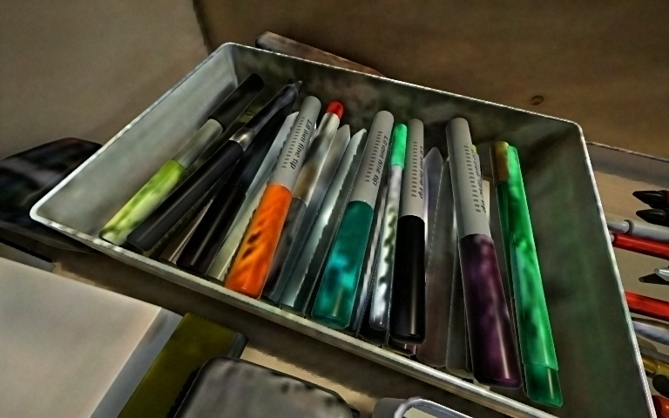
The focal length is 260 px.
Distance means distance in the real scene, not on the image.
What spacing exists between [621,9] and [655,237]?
123 millimetres

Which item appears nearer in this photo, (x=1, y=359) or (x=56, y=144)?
(x=1, y=359)

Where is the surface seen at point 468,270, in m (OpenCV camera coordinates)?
(0.054, 0.025, 0.103)

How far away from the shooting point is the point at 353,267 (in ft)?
0.32

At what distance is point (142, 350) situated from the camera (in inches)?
4.05

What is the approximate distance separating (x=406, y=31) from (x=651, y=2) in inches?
4.88

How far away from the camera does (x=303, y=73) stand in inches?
6.92

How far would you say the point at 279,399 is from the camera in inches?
2.79

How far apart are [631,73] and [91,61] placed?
327 millimetres

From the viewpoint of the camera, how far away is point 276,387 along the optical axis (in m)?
0.07

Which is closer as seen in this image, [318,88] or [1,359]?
[1,359]

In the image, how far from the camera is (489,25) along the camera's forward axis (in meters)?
0.16

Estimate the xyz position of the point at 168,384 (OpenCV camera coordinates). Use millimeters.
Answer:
(-65, 68, 100)

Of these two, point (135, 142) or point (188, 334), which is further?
point (135, 142)

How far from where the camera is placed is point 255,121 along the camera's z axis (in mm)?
145

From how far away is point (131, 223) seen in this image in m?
0.11

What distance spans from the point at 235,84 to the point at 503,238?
0.21 meters

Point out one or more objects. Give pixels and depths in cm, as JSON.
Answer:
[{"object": "plum marker", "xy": [488, 367], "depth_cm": 8.1}, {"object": "teal marker", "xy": [341, 296], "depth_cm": 8.8}, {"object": "orange marker", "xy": [257, 239], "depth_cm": 10.4}, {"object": "green marker", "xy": [542, 376], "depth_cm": 8.8}]
